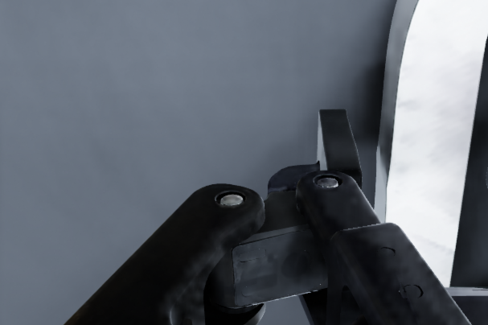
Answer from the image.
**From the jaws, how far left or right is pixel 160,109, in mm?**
70 mm to the left

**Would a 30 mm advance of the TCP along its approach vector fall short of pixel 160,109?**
nope

